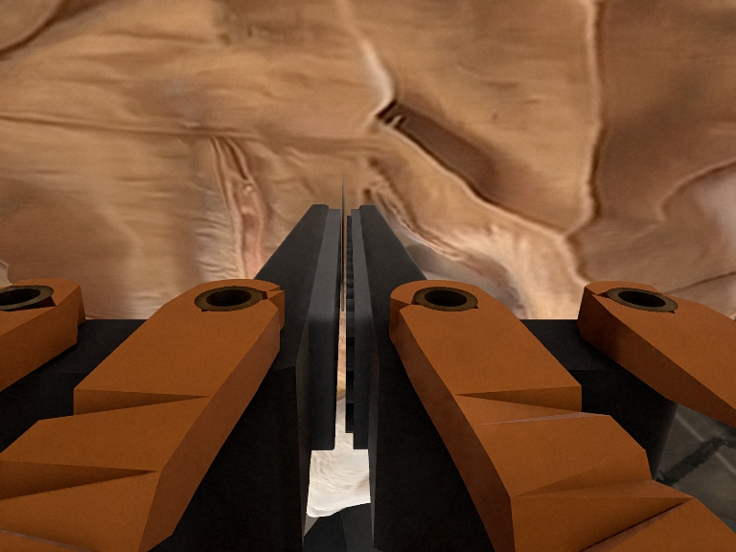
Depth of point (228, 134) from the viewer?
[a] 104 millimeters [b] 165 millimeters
a
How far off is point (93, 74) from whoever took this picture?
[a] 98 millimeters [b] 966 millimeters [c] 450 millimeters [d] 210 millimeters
a
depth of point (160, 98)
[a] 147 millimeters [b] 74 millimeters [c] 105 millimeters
c
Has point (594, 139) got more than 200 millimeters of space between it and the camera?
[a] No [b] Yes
a
